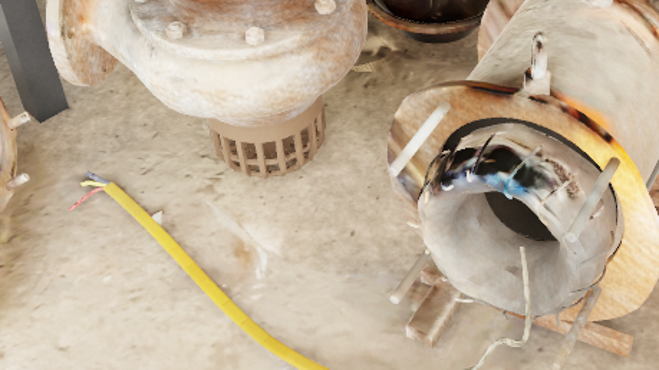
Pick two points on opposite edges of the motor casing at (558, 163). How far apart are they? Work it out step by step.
Actual span ≈ 25.2 cm
Edges: (409, 95), (654, 207)
Apparent span = √((654 − 409)² + (207 − 95)²) = 269 px
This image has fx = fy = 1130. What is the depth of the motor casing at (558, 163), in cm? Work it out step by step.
Distance from the camera = focal length × actual span / apparent span = 1130 × 25.2 / 269 = 105.9 cm
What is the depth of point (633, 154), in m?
1.067
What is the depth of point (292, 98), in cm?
122.9
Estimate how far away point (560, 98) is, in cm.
104.6
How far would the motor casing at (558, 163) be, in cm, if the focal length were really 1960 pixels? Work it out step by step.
Distance from the camera = focal length × actual span / apparent span = 1960 × 25.2 / 269 = 183.6 cm
